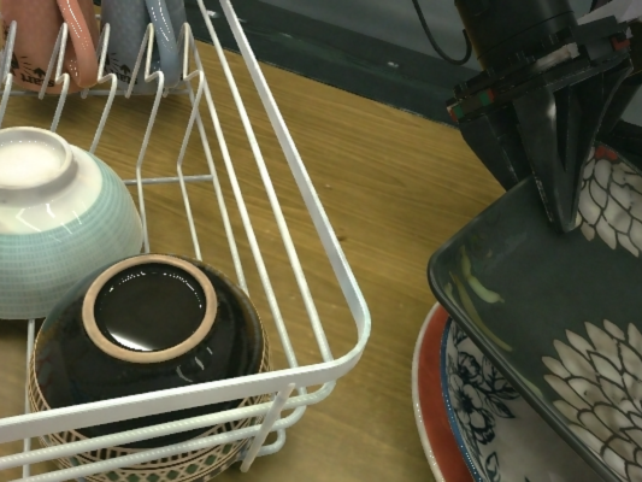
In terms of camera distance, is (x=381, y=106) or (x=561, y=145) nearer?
(x=561, y=145)

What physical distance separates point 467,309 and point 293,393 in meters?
0.108

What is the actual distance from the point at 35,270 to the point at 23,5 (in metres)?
0.207

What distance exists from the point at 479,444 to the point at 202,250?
0.203 meters

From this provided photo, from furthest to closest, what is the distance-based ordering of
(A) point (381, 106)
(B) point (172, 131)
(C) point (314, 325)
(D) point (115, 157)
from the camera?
(A) point (381, 106) → (B) point (172, 131) → (D) point (115, 157) → (C) point (314, 325)

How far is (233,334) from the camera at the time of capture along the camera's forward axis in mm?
230

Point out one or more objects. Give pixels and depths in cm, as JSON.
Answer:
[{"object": "white wire dish rack", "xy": [360, 310], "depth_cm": 19.3}]

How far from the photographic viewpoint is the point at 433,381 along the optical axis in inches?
11.53

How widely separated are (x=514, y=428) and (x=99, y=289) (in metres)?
0.205

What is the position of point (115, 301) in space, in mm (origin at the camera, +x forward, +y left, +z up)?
(224, 85, -25)

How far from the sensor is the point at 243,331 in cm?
23.6

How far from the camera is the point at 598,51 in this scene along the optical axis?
1.035 feet

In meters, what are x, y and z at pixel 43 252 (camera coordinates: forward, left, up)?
(0.259, 0.133, -0.006)

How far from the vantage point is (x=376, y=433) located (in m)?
0.290

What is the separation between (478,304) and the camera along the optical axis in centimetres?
25.7

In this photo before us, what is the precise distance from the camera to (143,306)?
0.225m

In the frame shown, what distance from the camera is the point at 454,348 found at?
28.5 centimetres

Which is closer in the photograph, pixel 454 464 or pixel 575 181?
pixel 454 464
